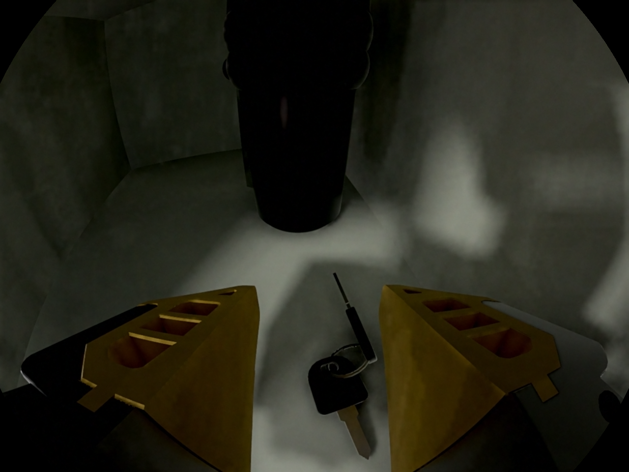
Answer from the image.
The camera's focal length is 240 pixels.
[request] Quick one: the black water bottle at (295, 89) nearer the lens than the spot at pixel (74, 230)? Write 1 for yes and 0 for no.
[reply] 1
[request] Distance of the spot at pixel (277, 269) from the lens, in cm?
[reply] 14.5 cm
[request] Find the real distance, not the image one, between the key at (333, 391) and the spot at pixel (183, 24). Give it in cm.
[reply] 36.8 cm
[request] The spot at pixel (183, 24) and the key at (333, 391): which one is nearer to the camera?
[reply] the key at (333, 391)
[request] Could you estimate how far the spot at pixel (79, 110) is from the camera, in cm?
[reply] 14.3 cm
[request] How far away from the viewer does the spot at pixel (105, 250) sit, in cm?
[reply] 14.9 cm
